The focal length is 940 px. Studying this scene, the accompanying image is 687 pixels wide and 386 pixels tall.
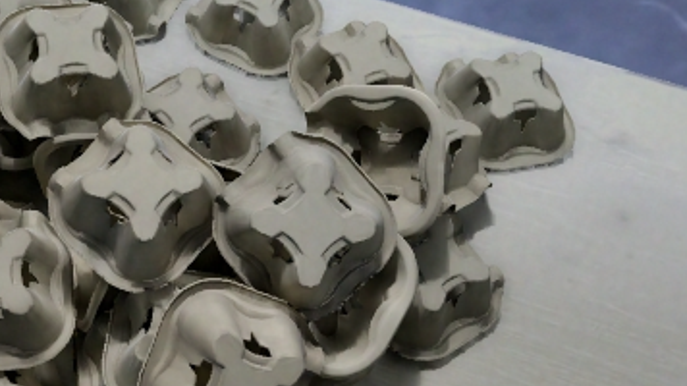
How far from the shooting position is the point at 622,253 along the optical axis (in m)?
0.781

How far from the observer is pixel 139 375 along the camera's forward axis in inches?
23.07

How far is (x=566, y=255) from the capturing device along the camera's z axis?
77.4 centimetres

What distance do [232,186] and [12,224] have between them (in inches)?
6.99

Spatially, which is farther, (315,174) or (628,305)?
(628,305)

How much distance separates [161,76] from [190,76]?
70mm

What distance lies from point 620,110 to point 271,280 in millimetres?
380

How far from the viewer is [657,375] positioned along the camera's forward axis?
738 millimetres

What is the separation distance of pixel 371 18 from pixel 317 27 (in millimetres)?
51

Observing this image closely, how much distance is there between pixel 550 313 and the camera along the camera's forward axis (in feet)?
2.459

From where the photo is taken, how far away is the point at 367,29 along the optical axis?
2.594 ft

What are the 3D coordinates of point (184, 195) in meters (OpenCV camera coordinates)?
(-0.101, 0.002, 0.590)

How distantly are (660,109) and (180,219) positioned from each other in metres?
0.455

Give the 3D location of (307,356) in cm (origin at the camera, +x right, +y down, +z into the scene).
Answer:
(-2.4, 10.4, 61.5)

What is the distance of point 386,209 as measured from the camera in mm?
644

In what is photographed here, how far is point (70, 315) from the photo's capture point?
64.5 cm

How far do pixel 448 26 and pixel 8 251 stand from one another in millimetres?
451

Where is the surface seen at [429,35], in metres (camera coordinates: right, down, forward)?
(0.076, -0.142, 0.860)

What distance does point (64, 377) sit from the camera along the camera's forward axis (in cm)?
67.4
